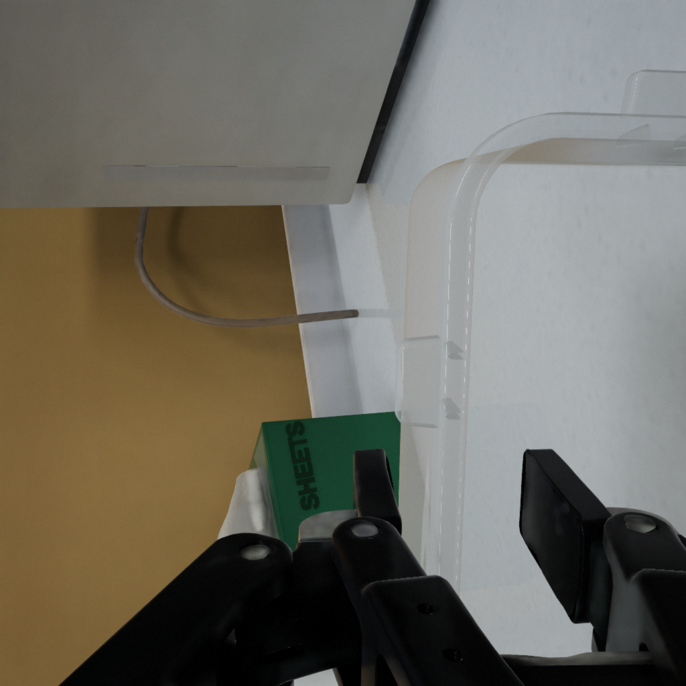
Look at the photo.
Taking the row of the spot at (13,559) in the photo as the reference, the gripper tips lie above it.
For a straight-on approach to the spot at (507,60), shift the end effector 0.072m right and 0.129m up.
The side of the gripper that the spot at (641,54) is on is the right.
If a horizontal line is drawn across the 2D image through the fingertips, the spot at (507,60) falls above it.
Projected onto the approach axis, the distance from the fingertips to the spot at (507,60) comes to 0.237m.
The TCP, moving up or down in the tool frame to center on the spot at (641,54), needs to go 0.115m up.
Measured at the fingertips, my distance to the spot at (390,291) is 0.420m.
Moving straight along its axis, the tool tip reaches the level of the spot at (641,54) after 0.128m.
